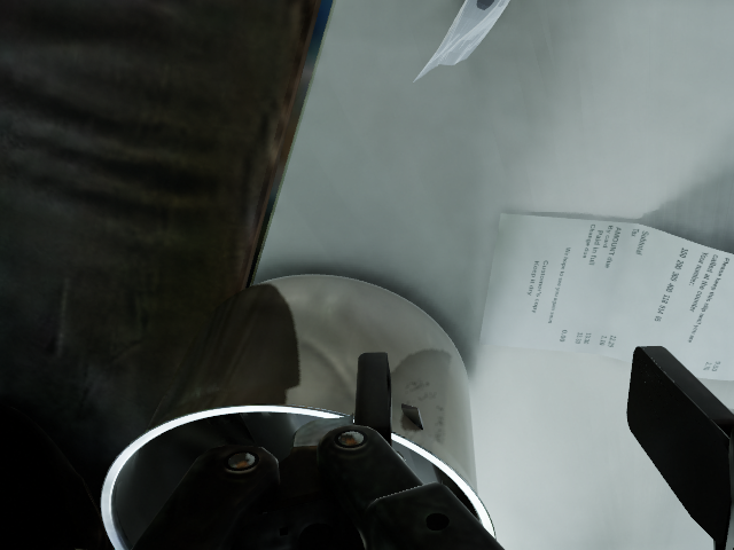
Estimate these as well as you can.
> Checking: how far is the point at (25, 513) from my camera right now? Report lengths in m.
0.658 m
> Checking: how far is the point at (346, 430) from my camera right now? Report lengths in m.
0.120 m
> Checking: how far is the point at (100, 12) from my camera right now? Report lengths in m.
0.490 m
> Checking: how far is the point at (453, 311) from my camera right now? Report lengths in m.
0.349 m
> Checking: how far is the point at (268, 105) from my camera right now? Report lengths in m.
0.519 m
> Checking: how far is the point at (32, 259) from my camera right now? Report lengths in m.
0.626 m
